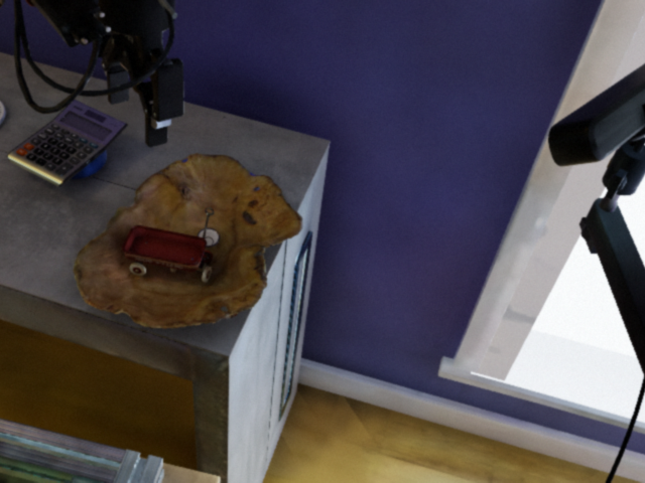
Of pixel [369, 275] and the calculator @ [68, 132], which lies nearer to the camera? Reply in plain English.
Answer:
the calculator @ [68, 132]
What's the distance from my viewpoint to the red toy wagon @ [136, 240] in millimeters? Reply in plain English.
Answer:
Somewhere near 952 mm.
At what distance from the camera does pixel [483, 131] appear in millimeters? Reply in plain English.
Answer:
About 1152 mm.
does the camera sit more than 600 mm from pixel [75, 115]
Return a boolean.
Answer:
True
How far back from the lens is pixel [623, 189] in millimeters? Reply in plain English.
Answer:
The depth is 572 mm.
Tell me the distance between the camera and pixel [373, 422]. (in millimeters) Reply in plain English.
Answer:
The depth is 1704 mm.
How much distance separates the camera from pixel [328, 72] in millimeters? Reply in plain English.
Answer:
Depth: 1149 mm.
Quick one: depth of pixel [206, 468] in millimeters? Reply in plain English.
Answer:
Maybe 1129 mm.
